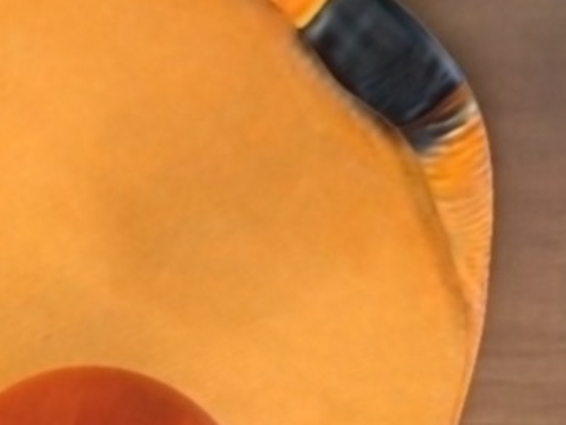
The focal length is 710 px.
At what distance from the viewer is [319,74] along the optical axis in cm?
15.4

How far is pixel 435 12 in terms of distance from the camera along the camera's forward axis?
15.3cm

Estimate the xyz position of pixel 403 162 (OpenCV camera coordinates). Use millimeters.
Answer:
(26, -11, 166)

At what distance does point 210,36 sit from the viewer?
0.481 ft

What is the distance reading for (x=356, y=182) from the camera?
0.17 m

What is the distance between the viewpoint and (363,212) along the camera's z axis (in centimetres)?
17.3

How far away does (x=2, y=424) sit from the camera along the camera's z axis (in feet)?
0.33

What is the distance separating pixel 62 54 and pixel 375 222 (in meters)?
0.08

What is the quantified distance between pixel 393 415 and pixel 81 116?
0.12 meters

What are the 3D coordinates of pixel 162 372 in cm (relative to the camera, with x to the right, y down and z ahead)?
(-3.4, 4.4, 19.4)

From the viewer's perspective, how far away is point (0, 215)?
16.2 cm

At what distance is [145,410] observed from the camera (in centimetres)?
10.5

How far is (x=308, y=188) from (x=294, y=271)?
2.4 cm

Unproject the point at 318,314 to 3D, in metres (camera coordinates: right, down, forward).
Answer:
(0.008, 0.027, 0.189)

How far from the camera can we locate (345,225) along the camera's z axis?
0.17 m
